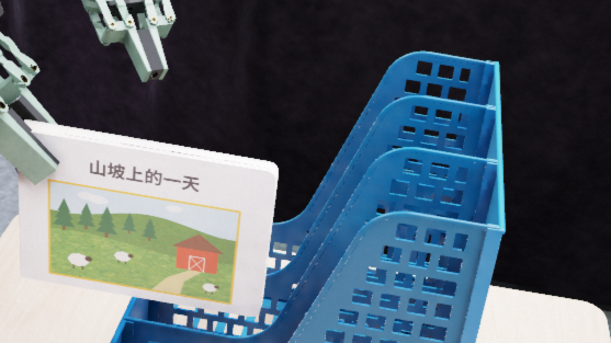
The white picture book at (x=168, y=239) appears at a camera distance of 75 centimeters.
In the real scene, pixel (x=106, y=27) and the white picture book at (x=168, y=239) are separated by 40 centimeters, point to point.
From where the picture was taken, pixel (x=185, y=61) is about 218 centimeters away.
